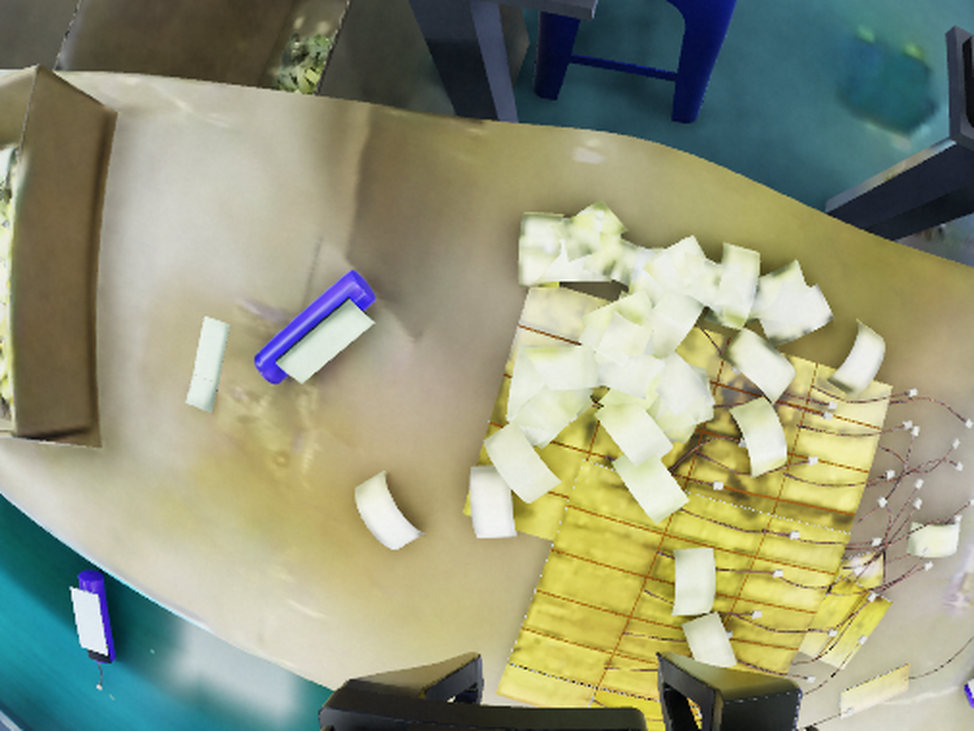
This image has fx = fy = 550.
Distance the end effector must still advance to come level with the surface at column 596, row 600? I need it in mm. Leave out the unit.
81
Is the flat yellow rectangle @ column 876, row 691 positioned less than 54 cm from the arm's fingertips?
yes
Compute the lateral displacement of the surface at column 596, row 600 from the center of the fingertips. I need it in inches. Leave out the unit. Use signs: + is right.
+0.5
